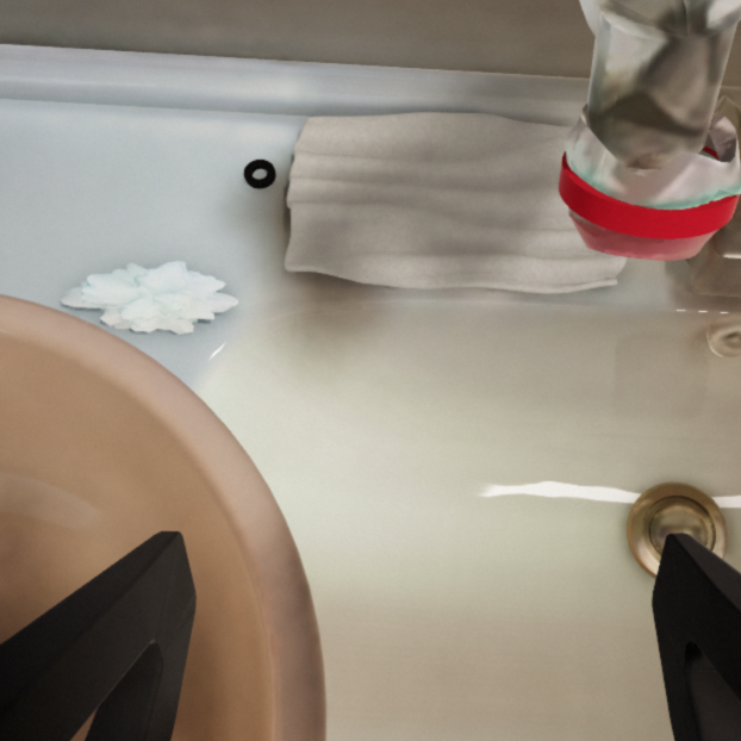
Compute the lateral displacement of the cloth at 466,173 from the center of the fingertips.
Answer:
17 millimetres to the right
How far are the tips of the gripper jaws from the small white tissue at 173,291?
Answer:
296 millimetres
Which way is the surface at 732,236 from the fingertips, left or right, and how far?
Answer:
136 millimetres to the right
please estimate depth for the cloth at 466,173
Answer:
395 millimetres
